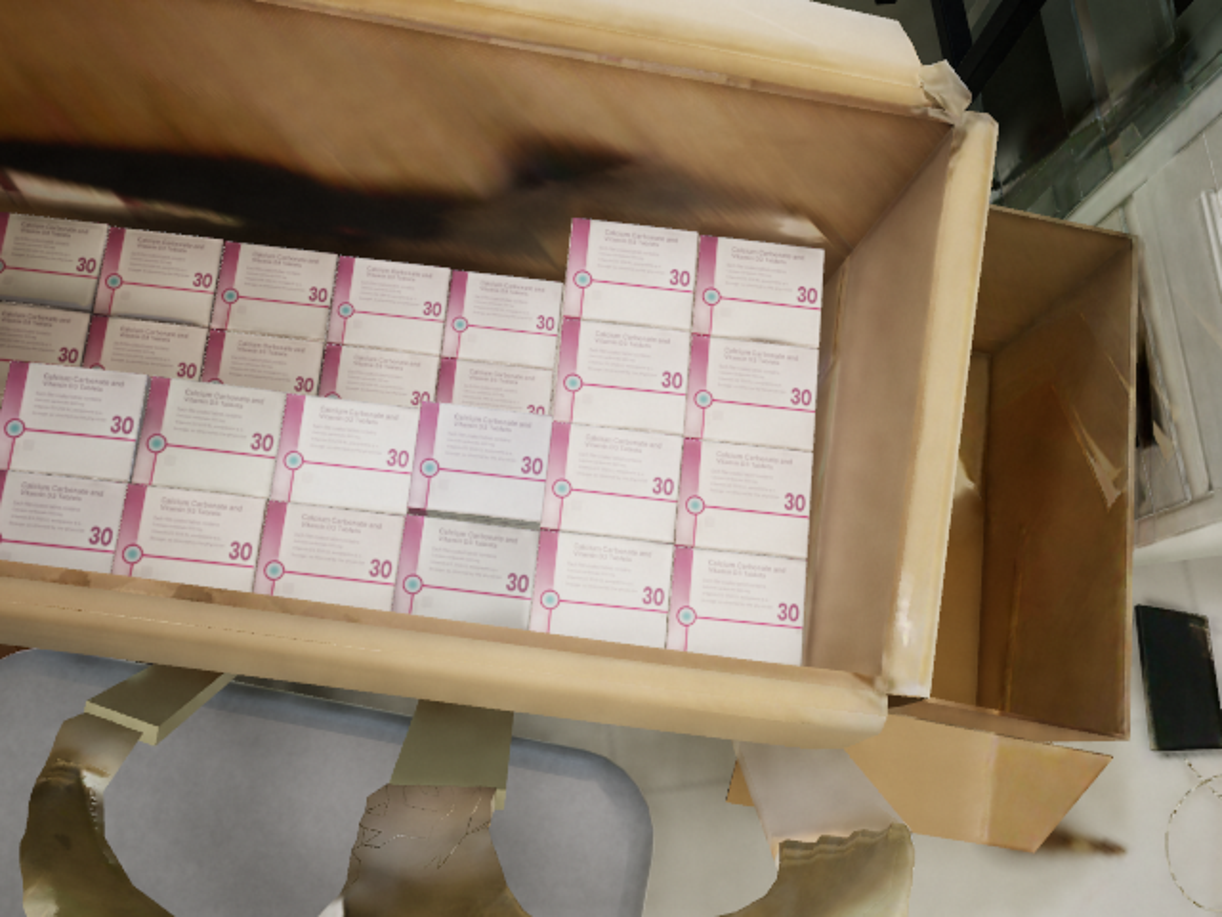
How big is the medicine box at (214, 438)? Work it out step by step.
True size ~ 6.2 cm
Edges: (141, 429), (278, 447)
Size in the image = sqrt((278 - 141)**2 + (447 - 429)**2) = 138 px
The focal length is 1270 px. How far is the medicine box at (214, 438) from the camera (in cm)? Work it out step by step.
Distance from the camera = focal length * true size / size in the image = 1270 * 6.2 / 138 = 57.1 cm
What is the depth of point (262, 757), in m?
0.84
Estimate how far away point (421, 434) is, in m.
0.58
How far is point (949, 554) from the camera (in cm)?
118.1
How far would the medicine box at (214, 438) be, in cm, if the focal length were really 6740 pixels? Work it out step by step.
Distance from the camera = focal length * true size / size in the image = 6740 * 6.2 / 138 = 302.8 cm
